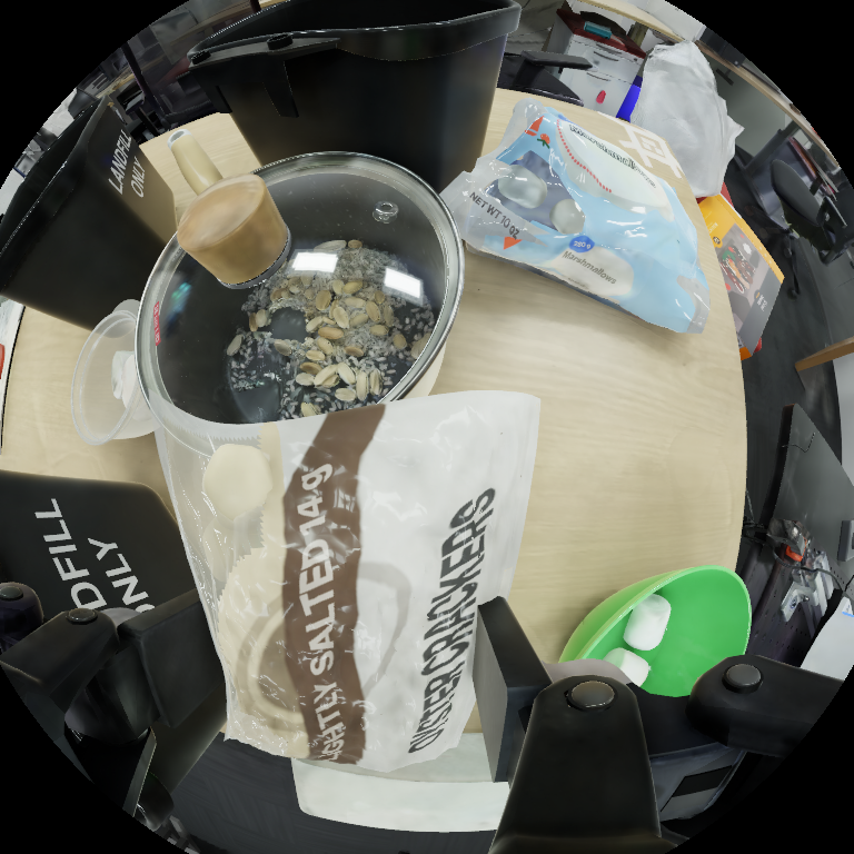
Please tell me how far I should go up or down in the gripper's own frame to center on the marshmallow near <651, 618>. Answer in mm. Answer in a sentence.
The up/down offset of the marshmallow near <651, 618> from the tool axis, in the gripper's frame, is 68 mm down.
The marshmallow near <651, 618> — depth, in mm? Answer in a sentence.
Relative to the camera, the marshmallow near <651, 618> sits at a depth of 164 mm.
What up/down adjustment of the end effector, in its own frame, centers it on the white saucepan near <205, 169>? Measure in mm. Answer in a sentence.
In the gripper frame, the vertical correction needed to align with the white saucepan near <205, 169> is 234 mm up.
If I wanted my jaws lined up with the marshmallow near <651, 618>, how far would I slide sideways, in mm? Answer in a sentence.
The side offset from the fingertips to the marshmallow near <651, 618> works out to 167 mm right.
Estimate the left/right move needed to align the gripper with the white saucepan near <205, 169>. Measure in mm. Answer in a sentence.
The lateral shift required before the jaws line up with the white saucepan near <205, 169> is 136 mm left.
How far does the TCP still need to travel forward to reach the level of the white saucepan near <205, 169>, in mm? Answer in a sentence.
The remaining forward travel before the fingers are even with the white saucepan near <205, 169> is 49 mm.
